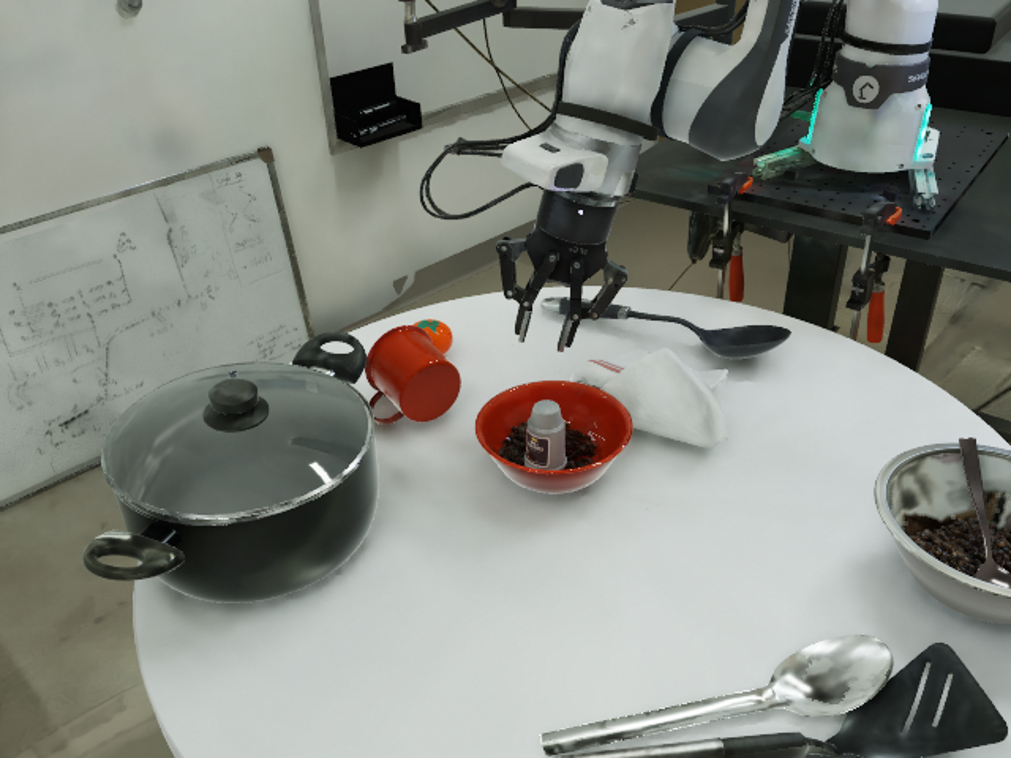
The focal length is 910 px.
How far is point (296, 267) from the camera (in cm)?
240.2
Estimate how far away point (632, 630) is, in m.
0.784
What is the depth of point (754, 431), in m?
1.016
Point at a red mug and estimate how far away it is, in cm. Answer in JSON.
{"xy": [417, 395], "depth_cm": 101.6}
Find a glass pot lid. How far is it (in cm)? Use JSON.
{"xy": [229, 438], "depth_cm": 80.9}
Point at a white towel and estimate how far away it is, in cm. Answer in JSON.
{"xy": [653, 381], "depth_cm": 100.8}
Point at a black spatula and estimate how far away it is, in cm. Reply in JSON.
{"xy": [872, 731], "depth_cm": 67.6}
